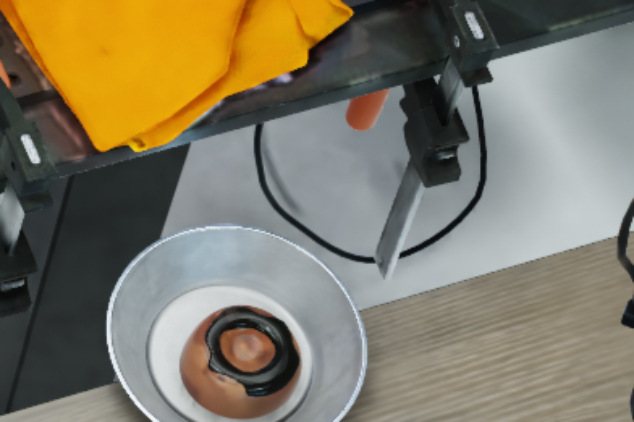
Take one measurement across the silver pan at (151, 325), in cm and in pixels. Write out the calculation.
Real size ≈ 12.5 cm
Edge pixels: (129, 396), (365, 373)
Size in pixels = √((365 - 129)² + (396 - 373)²) = 237 px
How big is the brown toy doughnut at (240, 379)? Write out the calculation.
Real size ≈ 6.2 cm
Edge pixels: (199, 405), (283, 321)
Size in pixels = √((283 - 199)² + (405 - 321)²) = 119 px
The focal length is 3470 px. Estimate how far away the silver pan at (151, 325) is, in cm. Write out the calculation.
Depth = focal length × real size / size in pixels = 3470 × 12.5 / 237 = 183.0 cm
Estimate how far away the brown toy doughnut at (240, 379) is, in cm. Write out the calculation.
Depth = focal length × real size / size in pixels = 3470 × 6.2 / 119 = 180.8 cm
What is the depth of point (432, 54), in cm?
192.1
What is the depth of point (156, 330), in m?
1.808
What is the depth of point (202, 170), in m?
2.681
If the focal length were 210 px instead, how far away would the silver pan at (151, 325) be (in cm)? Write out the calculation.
Depth = focal length × real size / size in pixels = 210 × 12.5 / 237 = 11.1 cm
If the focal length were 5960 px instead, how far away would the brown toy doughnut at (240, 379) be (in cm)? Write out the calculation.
Depth = focal length × real size / size in pixels = 5960 × 6.2 / 119 = 310.5 cm
